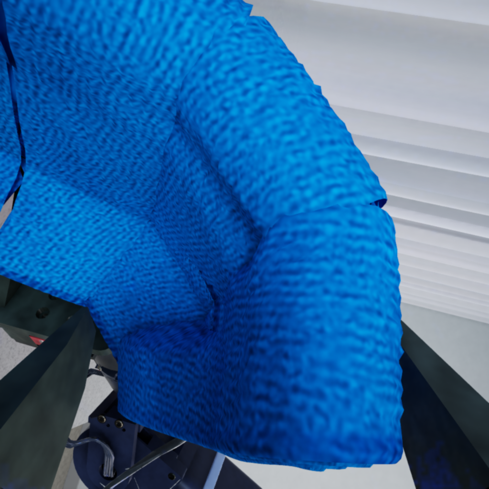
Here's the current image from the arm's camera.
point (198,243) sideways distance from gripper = 0.01 metres left
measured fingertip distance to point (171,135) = 0.05 metres
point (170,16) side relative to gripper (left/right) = left
